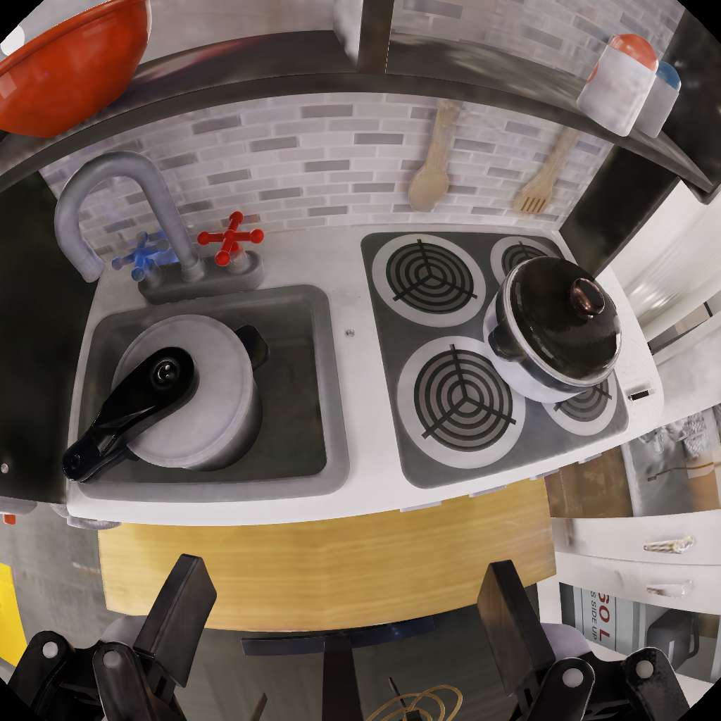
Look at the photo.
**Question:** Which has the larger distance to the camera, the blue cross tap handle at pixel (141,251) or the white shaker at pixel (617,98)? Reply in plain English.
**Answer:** The farther one is the blue cross tap handle.

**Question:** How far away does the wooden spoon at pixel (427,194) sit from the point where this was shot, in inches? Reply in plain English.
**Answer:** Maybe 11.7 inches.

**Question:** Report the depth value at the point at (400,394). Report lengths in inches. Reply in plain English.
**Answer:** That's 10.4 inches.

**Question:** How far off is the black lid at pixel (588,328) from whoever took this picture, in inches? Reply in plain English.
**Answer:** Somewhere near 8.4 inches.

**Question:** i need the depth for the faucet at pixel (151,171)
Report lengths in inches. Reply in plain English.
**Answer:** The faucet at pixel (151,171) sits about 6.5 inches away.

